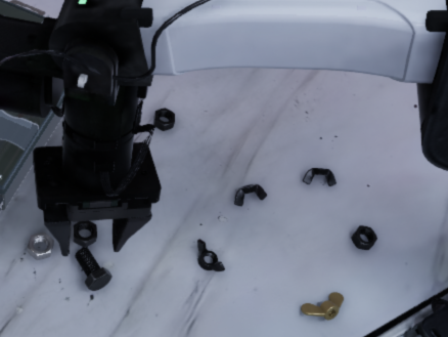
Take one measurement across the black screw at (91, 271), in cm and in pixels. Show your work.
Real span ≈ 4.2 cm
Opposite edges: (75, 255), (105, 286)
Apparent span = sqrt((105 - 75)^2 + (286 - 255)^2) = 43 px
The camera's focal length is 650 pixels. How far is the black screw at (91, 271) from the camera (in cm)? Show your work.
Depth = focal length * real span / apparent span = 650 * 4.2 / 43 = 63.5 cm
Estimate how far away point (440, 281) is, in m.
0.713
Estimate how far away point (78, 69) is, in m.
0.416
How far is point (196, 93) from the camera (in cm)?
79.8
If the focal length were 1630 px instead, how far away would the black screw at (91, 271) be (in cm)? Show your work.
Depth = focal length * real span / apparent span = 1630 * 4.2 / 43 = 159.2 cm
